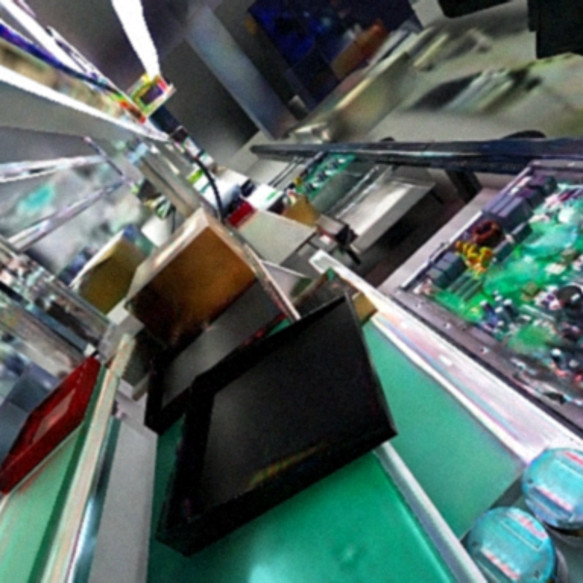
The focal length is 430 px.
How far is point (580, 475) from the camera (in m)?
0.316
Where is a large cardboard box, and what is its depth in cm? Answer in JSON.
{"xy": [169, 275], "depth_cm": 59.5}
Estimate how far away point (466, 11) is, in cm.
24.1
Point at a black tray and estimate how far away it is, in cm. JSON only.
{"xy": [322, 395], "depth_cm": 33.3}
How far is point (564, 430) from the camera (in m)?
0.376
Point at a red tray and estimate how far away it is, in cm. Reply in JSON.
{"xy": [38, 425], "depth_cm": 74.1}
